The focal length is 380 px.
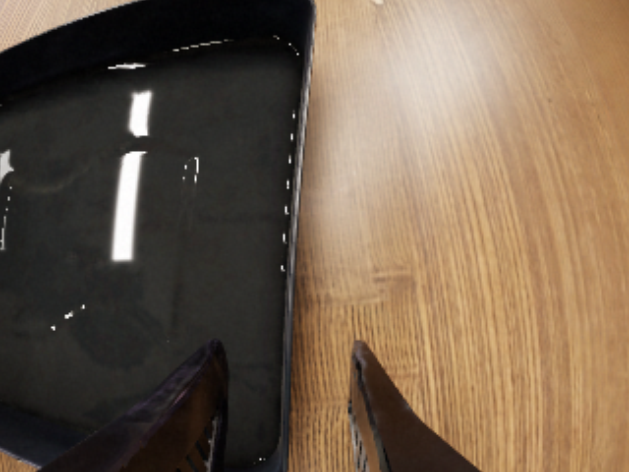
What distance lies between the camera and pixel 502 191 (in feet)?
0.454

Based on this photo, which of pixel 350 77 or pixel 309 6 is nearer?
pixel 309 6

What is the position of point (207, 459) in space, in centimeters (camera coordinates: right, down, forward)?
(-2.5, 5.0, 7.4)

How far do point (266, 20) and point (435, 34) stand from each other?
0.077m

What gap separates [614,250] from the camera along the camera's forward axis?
0.128 meters

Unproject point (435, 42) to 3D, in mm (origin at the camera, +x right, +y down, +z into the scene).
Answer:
(54, -90, 155)

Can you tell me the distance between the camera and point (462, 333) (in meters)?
0.130

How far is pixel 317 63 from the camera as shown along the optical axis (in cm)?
15.9

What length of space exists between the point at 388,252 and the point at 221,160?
71 millimetres

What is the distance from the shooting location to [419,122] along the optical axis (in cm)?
14.8

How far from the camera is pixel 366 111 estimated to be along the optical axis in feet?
0.498

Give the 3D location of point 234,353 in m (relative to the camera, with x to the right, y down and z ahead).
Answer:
(-0.028, 0.040, 0.126)

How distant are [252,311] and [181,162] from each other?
64 mm

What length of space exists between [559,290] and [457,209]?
5.3cm

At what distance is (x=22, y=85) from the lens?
16.5 centimetres

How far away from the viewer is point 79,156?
0.152 meters

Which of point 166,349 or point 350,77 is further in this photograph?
point 350,77

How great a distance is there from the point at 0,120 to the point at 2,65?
0.036 metres

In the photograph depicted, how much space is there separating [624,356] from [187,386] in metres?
0.164

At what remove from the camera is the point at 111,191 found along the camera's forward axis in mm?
143
